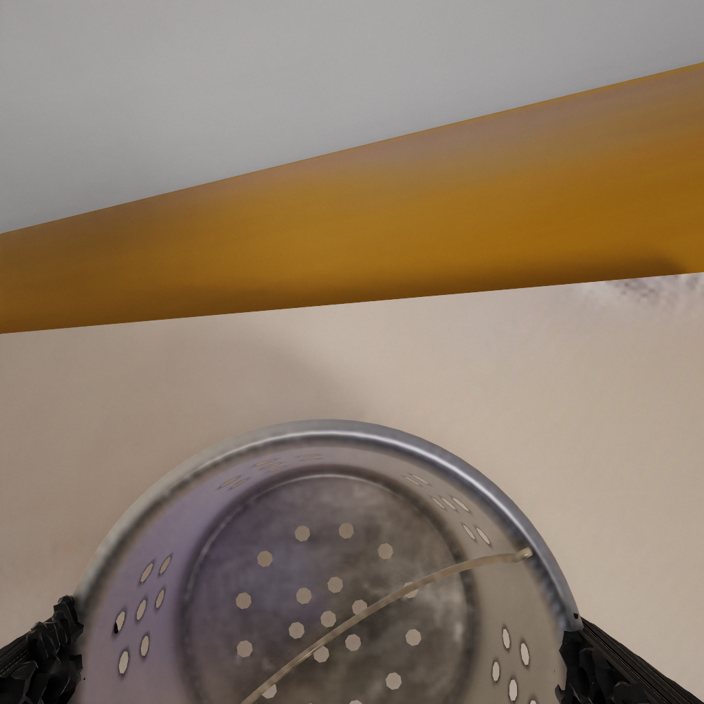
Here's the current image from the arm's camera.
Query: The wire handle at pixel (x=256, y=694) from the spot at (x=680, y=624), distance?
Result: 4.4 in.
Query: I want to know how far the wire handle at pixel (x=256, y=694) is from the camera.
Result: 3.8 in.
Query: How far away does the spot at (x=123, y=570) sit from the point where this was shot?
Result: 3.2 in.
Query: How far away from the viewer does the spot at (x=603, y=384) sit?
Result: 6.1 in.
